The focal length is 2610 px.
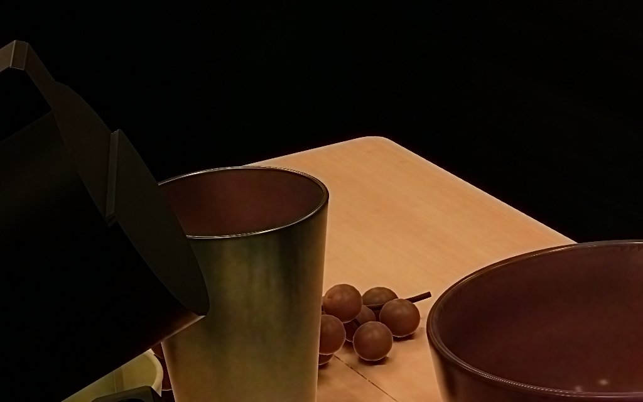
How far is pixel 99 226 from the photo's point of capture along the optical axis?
50.7cm

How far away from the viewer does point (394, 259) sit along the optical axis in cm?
118.8

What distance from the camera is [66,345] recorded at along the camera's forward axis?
517 millimetres

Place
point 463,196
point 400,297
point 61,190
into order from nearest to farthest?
1. point 61,190
2. point 400,297
3. point 463,196

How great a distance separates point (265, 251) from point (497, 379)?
0.368 ft

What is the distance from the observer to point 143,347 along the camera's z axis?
529 millimetres

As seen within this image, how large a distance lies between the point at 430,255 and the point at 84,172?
0.683m

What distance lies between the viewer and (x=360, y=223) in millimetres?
1234

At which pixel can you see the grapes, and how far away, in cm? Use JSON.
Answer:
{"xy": [366, 311], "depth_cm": 109.6}

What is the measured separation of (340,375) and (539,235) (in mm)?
169

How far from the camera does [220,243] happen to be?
940 mm

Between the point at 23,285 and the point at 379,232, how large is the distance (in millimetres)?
716

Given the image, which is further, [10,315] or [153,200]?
[153,200]

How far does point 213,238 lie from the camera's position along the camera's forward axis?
0.940m

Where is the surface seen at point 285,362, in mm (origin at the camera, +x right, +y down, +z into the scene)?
(-13, 60, 971)

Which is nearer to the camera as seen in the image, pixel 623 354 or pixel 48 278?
pixel 48 278

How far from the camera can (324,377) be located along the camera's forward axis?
1072mm

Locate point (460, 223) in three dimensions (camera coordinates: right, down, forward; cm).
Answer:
(6.5, 1.1, 122.3)
